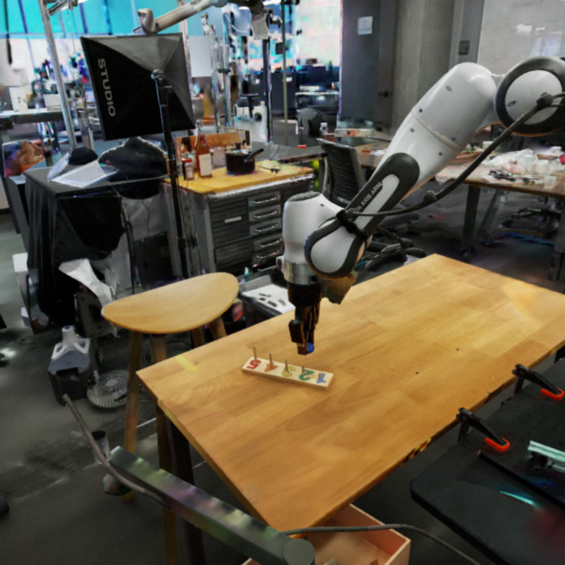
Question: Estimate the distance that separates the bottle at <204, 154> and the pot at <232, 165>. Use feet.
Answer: 0.5

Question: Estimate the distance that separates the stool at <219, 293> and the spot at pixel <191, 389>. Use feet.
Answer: 1.4

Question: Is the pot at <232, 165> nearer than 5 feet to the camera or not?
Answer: no

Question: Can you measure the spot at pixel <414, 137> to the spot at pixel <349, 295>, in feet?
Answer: 2.6

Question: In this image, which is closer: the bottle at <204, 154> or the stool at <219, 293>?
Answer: stool

